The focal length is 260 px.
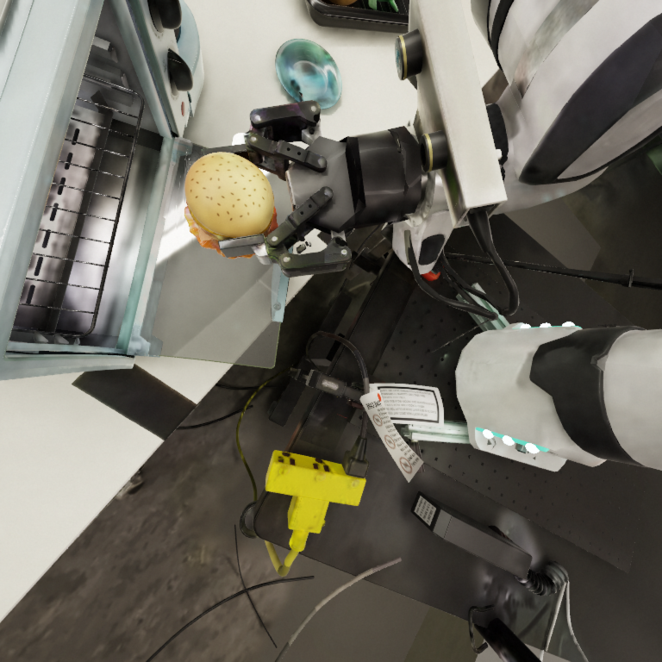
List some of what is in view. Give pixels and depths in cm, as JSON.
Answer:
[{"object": "teal plate", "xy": [302, 60], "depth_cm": 39.4}, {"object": "toy hamburger", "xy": [241, 191], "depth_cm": 19.6}]

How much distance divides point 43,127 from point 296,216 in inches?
5.44

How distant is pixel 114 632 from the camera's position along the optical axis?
0.852 metres

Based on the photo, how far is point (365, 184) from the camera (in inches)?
7.98

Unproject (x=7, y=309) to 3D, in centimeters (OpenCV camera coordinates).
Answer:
(-14.9, -1.0, 12.1)

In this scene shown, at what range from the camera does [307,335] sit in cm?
114.3

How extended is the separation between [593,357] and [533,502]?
32.0 cm

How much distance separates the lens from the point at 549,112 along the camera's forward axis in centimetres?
16.4

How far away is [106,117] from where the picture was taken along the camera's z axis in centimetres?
26.3

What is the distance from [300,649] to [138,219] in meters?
1.539

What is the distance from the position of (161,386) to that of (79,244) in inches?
6.55

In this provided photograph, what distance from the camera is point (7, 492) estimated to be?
10.03 inches

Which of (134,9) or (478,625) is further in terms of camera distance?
(478,625)

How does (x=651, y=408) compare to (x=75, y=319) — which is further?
(x=75, y=319)

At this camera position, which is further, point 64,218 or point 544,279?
point 544,279

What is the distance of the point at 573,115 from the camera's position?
15.6 cm

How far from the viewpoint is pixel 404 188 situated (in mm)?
209

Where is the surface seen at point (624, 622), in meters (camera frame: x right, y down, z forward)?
(0.503, 0.500, 0.449)
